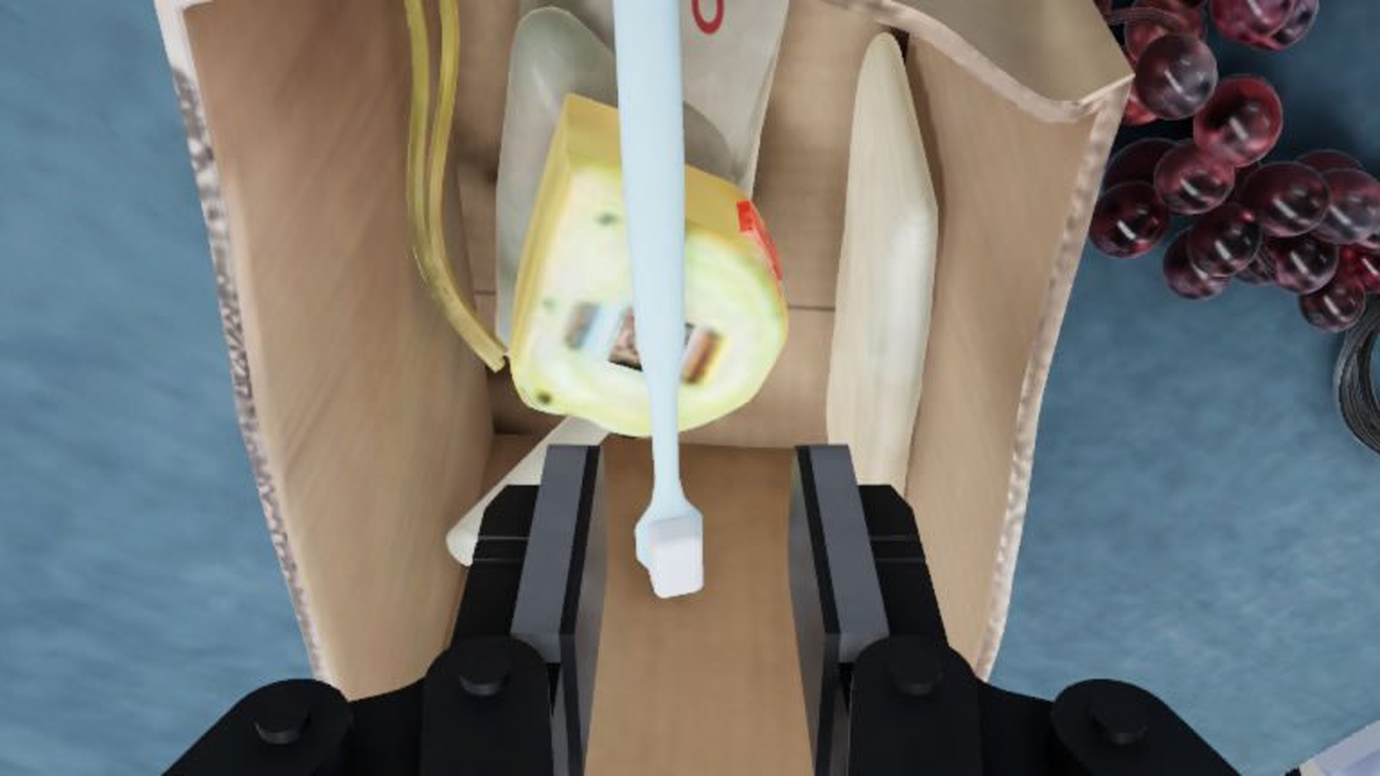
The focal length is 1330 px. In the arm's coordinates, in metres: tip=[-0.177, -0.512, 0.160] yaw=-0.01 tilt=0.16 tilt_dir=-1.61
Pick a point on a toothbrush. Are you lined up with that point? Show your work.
Toothbrush: pixel (654, 309)
Spot straight below the gripper: above the picture
Gap right in the picture ~ -0.009 m
Gap up in the picture ~ -0.069 m
Picture right, in the arm's axes = (cos(yaw), sin(yaw)) = (cos(-0.01), sin(-0.01)) = (1.000, -0.010)
Picture up, in the arm's axes = (-sin(yaw), cos(yaw)) = (0.010, 1.000)
Move = gap right * picture right + gap up * picture up = -0.009 * (1.000, -0.010) + (-0.069) * (0.010, 1.000) = (-0.010, -0.069) m
Target = tip + move = (-0.177, -0.512) + (-0.010, -0.069) = (-0.187, -0.581) m
Distance to move = sqrt((-0.010)**2 + (-0.069)**2) = 0.070 m
Lined up (within 0.02 m)? 0.070 >= 0.02, so no
